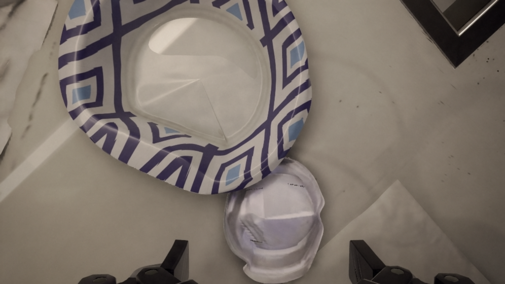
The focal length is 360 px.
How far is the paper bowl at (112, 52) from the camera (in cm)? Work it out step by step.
Real size ≈ 15.0 cm
Opposite edges: (62, 97), (311, 97)
Size in pixels = 311 - 62 = 249 px
Depth = focal length * real size / size in pixels = 360 * 15.0 / 249 = 21.7 cm
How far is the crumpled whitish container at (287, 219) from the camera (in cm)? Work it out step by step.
Real size ≈ 7.2 cm
Opposite edges: (234, 253), (323, 197)
Size in pixels = sqrt((323 - 234)^2 + (253 - 197)^2) = 105 px
Depth = focal length * real size / size in pixels = 360 * 7.2 / 105 = 24.7 cm
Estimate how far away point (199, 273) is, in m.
0.27
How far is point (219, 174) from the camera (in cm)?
22.6
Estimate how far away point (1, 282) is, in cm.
25.7
